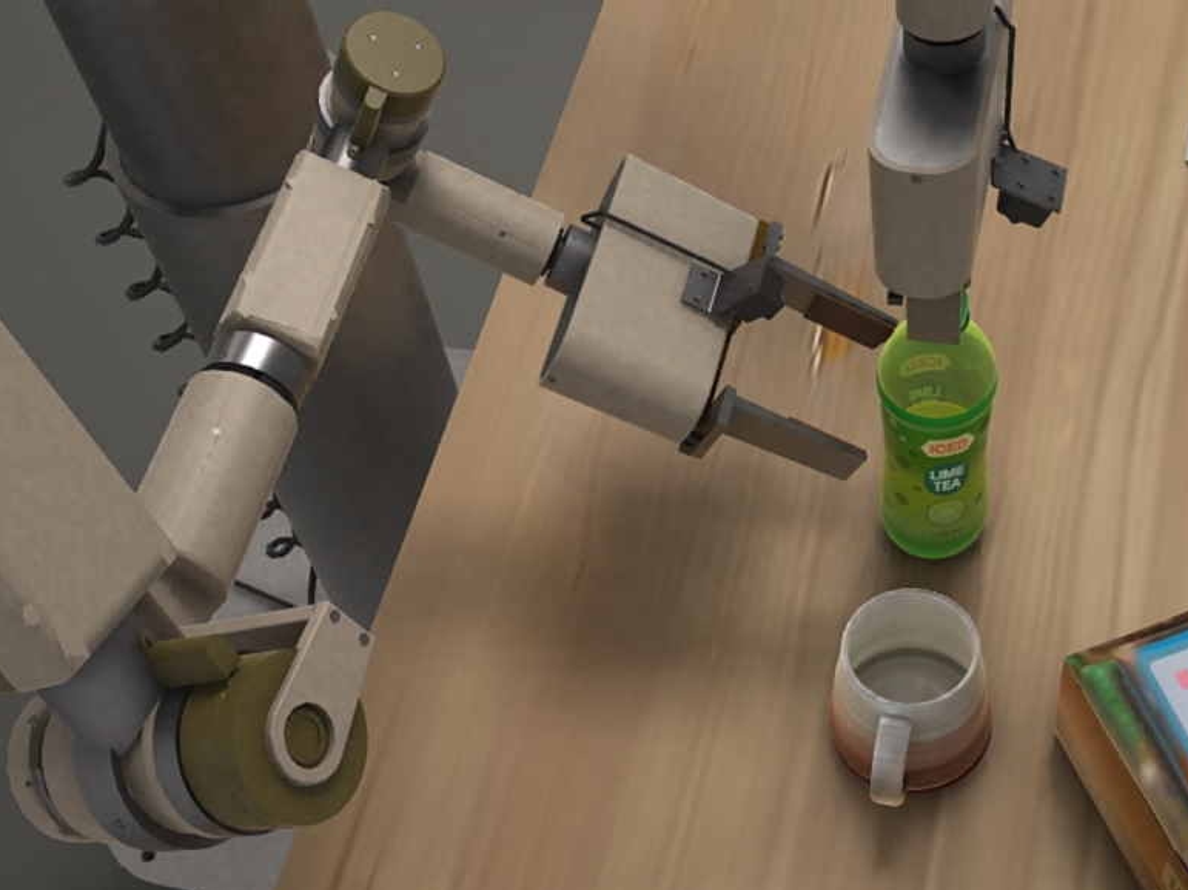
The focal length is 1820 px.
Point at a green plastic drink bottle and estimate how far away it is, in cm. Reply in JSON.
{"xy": [946, 515], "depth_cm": 105.3}
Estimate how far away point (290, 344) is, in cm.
83.1
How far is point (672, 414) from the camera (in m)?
0.95
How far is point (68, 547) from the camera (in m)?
0.63
